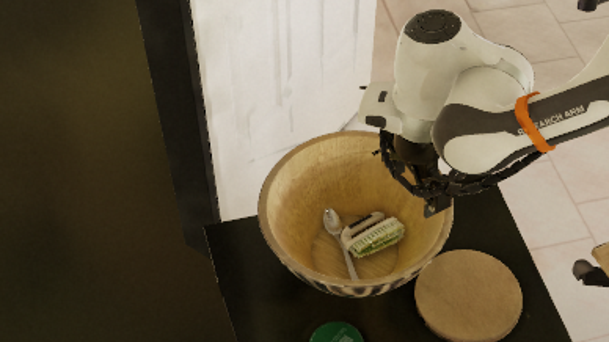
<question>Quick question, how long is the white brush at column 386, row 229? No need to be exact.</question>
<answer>Approx. 10 centimetres.</answer>
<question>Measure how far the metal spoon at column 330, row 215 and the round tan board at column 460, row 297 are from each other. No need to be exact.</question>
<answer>Approx. 27 centimetres.</answer>
